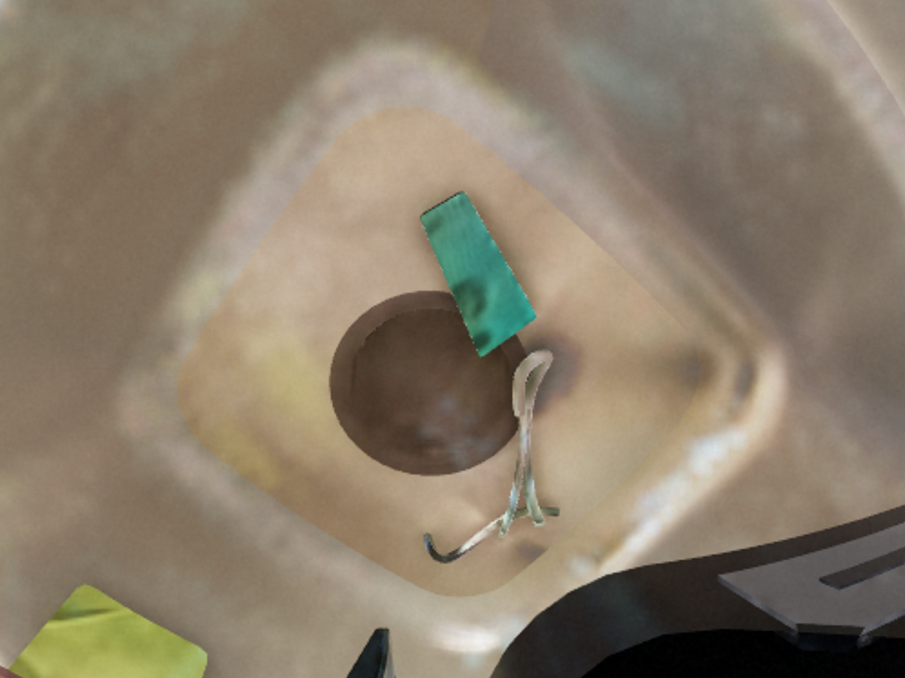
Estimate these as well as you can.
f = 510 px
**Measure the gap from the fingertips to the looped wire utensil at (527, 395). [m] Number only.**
0.146

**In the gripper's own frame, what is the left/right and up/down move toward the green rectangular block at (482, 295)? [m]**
right: 0.005, then up: 0.050

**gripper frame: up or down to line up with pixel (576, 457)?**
down

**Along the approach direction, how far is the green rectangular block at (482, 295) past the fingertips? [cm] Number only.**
14.1

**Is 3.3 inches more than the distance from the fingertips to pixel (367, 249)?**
nope

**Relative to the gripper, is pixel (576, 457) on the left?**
nope

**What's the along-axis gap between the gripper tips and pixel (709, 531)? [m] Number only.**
0.100

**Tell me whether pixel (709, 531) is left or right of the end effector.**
right

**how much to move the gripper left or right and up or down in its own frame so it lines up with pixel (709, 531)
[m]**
right: 0.123, then down: 0.063

